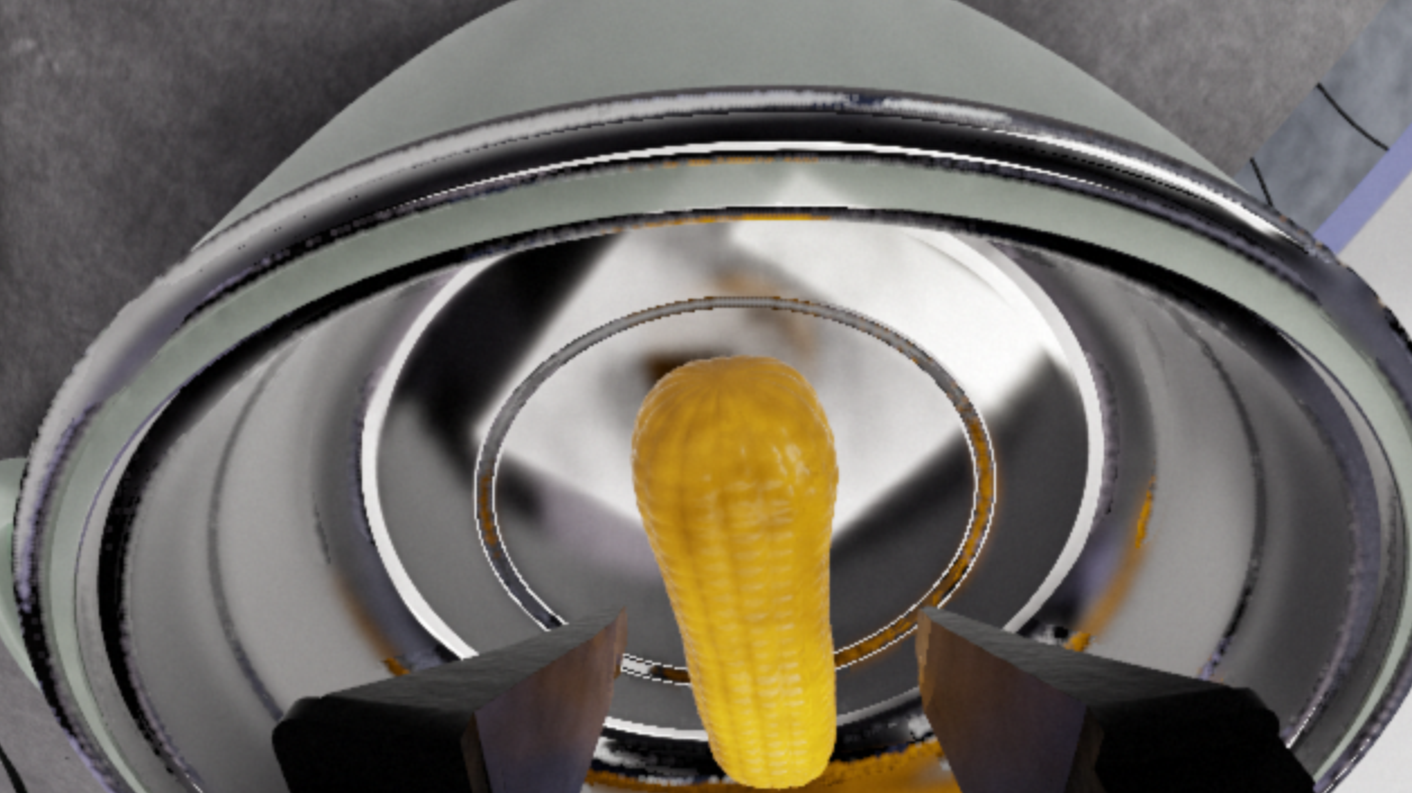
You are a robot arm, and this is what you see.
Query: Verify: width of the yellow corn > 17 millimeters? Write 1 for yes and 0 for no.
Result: 1
